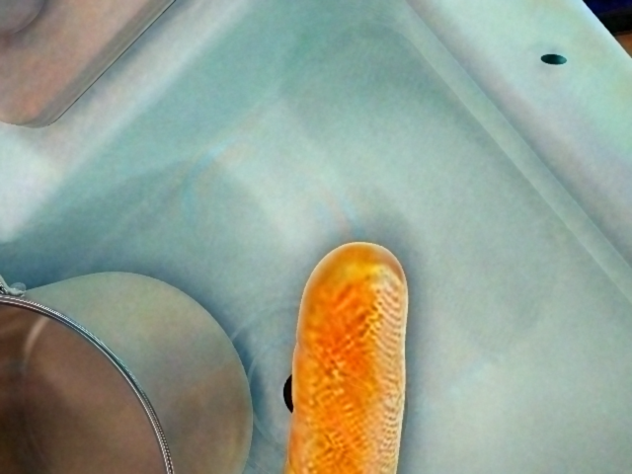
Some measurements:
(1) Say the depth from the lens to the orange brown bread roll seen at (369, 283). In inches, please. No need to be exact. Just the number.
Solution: 8
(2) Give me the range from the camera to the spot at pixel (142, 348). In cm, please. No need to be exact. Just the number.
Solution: 19
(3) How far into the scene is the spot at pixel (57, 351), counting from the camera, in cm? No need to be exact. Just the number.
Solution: 25
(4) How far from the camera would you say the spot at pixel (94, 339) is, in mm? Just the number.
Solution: 175
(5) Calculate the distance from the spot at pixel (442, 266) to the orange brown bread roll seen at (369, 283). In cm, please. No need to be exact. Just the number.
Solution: 3
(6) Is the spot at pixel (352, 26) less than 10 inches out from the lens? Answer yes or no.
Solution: yes
